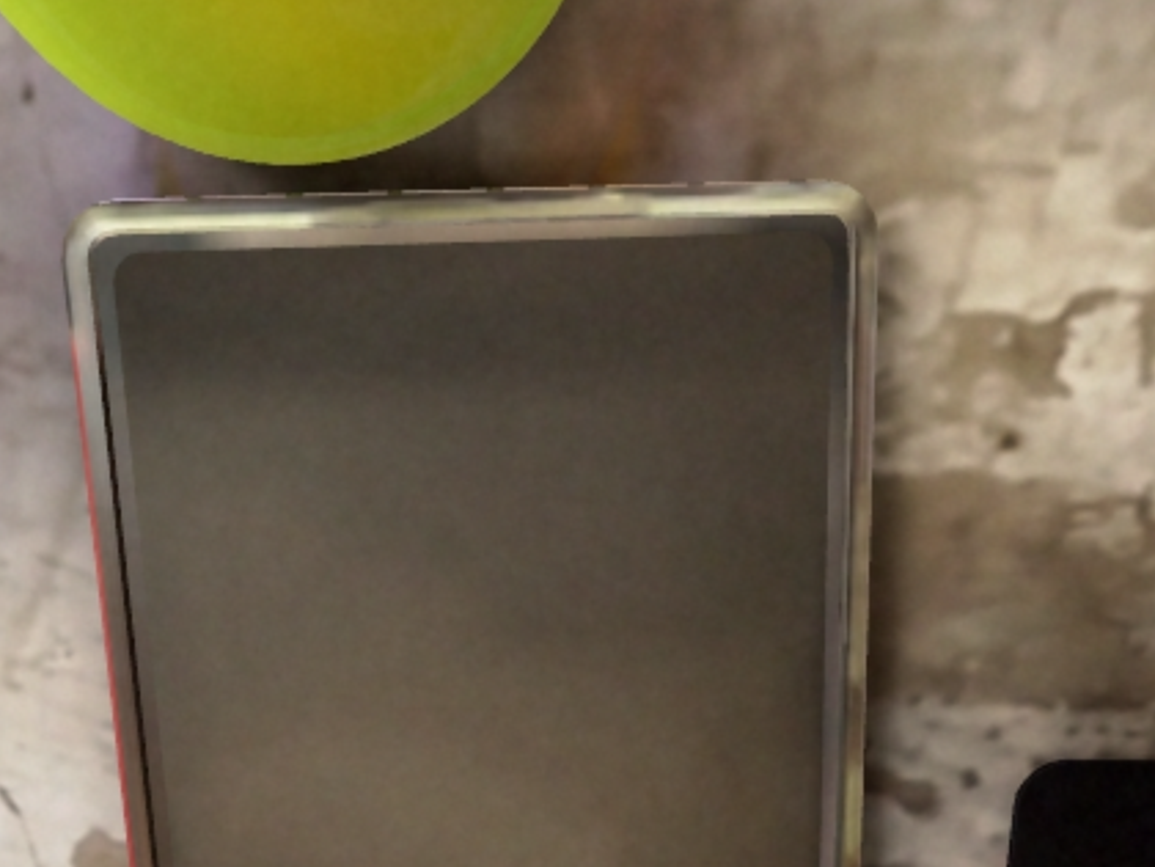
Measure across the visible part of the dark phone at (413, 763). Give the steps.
Physical size ≈ 8.4 cm
Edge pixels: (118, 763), (863, 763)
Apparent size = 863 - 118 = 745 px
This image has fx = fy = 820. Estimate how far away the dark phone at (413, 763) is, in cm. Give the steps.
Distance from the camera = focal length × physical size / apparent size = 820 × 8.4 / 745 = 9.2 cm
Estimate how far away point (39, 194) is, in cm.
9.9
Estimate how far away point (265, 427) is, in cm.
8.6
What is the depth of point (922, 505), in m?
0.102
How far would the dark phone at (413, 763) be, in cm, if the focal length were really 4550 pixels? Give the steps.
Distance from the camera = focal length × physical size / apparent size = 4550 × 8.4 / 745 = 51.3 cm
